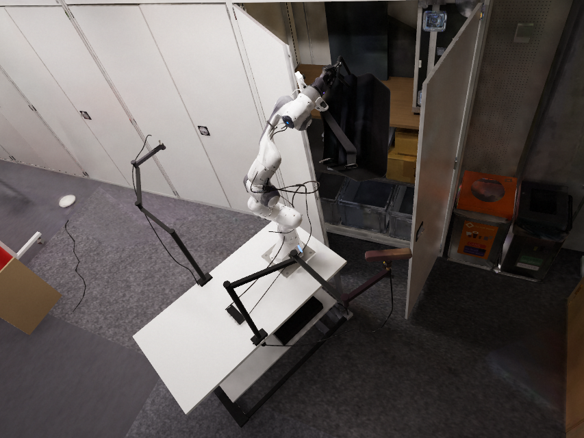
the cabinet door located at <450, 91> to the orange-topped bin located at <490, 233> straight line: 1.37 m
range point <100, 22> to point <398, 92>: 2.03 m
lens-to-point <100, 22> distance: 2.66 m
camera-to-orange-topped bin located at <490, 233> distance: 2.72 m
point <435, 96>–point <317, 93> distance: 0.47 m
